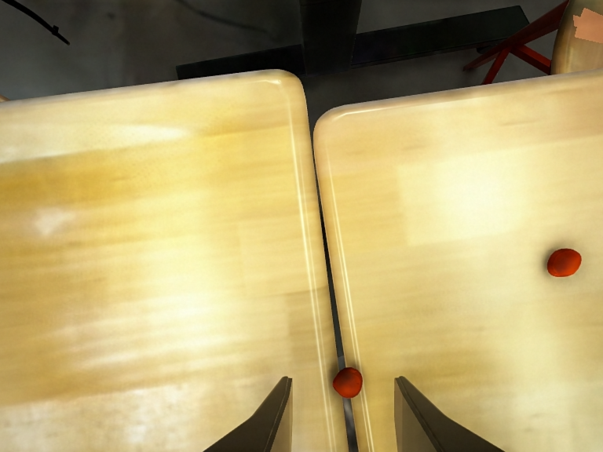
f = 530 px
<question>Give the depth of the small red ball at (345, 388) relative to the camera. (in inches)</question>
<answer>6.5 inches</answer>
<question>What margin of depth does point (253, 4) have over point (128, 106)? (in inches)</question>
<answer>38.2 inches</answer>
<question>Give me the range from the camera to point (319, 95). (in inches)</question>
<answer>44.6 inches</answer>
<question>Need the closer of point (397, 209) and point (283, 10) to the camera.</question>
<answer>Point (397, 209)</answer>
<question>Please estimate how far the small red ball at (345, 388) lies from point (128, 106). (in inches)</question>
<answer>4.5 inches</answer>
